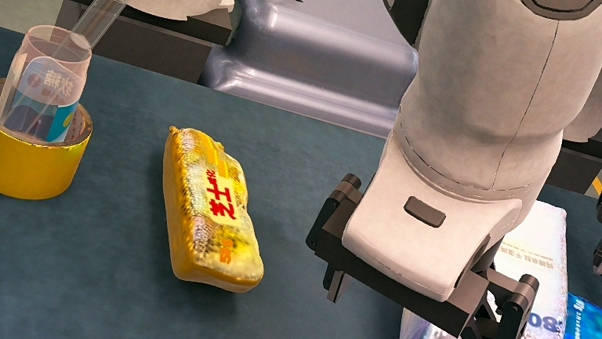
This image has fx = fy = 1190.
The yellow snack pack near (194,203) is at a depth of ninety centimetres.
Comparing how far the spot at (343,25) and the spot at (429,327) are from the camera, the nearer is the spot at (429,327).
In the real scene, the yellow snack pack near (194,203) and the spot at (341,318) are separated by fifteen centimetres, point to point.
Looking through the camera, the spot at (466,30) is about fifty-five centimetres away.
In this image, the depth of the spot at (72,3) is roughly one hundred twenty-six centimetres.
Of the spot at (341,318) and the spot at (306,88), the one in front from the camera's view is the spot at (341,318).
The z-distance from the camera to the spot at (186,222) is eighty-nine centimetres.
